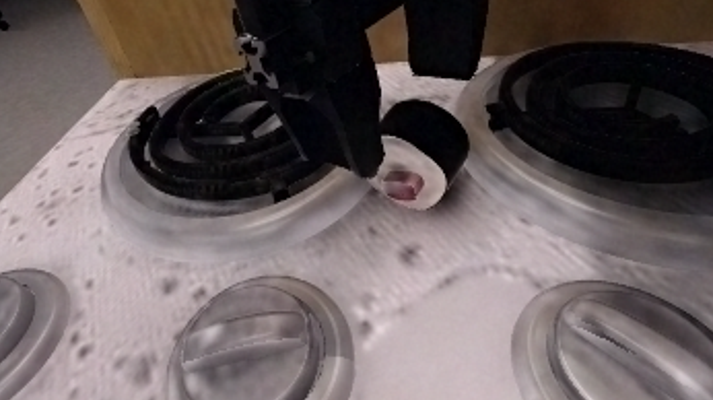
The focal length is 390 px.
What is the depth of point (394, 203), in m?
0.153
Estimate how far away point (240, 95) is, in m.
0.198
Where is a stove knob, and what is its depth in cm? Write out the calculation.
Pixel: (244, 345)
Opposite edges: (185, 391), (313, 327)
Size in pixels = sqrt((313 - 185)**2 + (391 - 327)**2) = 143 px
Real size ~ 3.5 cm
Distance from the camera = focal length * real size / size in pixels = 390 * 3.5 / 143 = 9.5 cm
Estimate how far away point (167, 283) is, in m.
0.138
